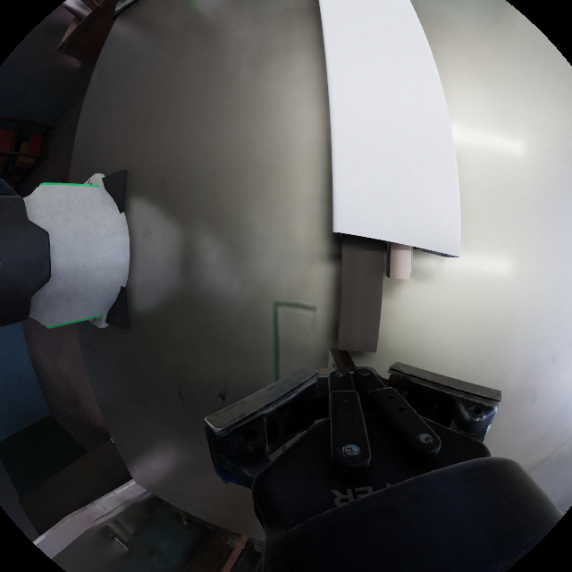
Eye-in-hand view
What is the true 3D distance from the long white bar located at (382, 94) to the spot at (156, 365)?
30.2 centimeters
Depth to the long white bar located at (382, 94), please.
11.1 centimeters
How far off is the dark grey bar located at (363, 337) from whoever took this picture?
14.6 centimeters
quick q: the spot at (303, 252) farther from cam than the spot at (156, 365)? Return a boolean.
false
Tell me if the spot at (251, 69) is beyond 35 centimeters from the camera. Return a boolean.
false
